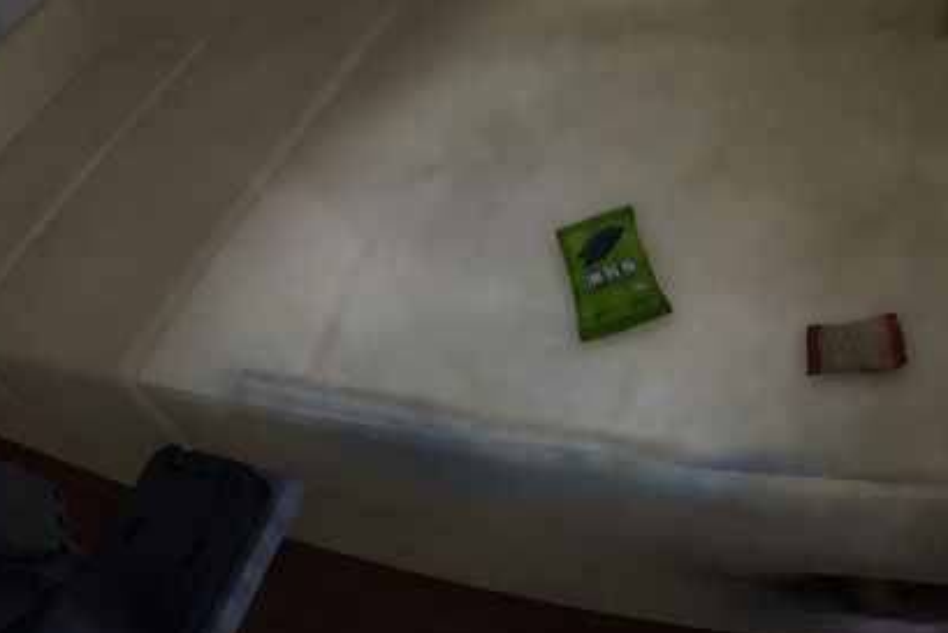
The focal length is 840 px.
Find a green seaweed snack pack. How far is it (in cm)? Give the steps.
Pixel: (608, 265)
Edge pixels: (573, 286), (648, 258)
Apparent size = sqrt((648 - 573)**2 + (286 - 258)**2) = 80 px
Actual size ~ 7.1 cm
Depth = focal length * actual size / apparent size = 840 * 7.1 / 80 = 74.5 cm
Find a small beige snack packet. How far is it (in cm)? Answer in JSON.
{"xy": [863, 355], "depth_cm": 58.3}
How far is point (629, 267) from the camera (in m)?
0.72
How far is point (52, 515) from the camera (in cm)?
23.8
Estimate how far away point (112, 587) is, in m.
0.26
